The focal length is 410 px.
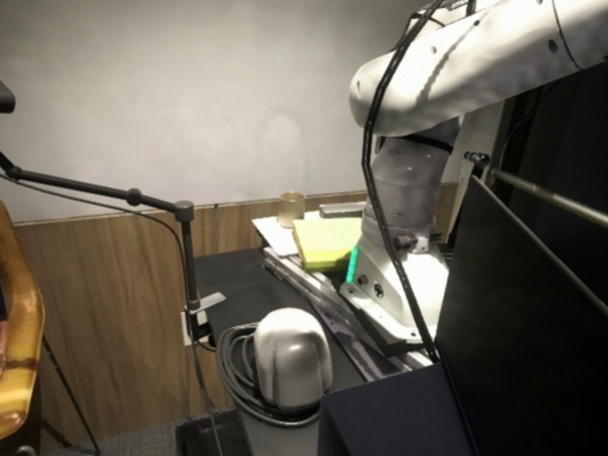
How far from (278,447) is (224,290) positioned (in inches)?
14.39

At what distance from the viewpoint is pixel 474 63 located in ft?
1.565

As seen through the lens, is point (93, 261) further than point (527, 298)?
Yes

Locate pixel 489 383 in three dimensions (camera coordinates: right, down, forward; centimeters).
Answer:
(16.3, 13.7, 36.2)

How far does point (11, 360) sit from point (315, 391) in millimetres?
712

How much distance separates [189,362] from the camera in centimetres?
152.4

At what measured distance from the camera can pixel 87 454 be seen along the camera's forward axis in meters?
1.482

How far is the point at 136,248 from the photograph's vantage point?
4.155 ft

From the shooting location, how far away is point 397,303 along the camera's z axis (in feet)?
2.035

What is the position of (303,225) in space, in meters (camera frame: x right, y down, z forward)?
(-0.002, -0.006, 0.880)

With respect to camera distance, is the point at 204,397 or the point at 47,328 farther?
the point at 204,397

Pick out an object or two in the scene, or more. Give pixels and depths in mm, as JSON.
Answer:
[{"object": "small white board", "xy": [266, 227], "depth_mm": 972}, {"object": "cable coil", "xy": [224, 361], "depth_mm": 637}, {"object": "yellow chair", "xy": [5, 239], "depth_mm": 999}, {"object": "white rounded block", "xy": [288, 383], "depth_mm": 525}]

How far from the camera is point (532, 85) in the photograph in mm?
481

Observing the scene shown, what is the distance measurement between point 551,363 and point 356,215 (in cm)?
75.2

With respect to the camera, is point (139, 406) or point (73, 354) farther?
point (139, 406)

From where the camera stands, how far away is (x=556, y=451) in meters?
0.260

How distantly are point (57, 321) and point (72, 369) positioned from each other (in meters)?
0.200

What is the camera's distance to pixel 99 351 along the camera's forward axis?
1376 mm
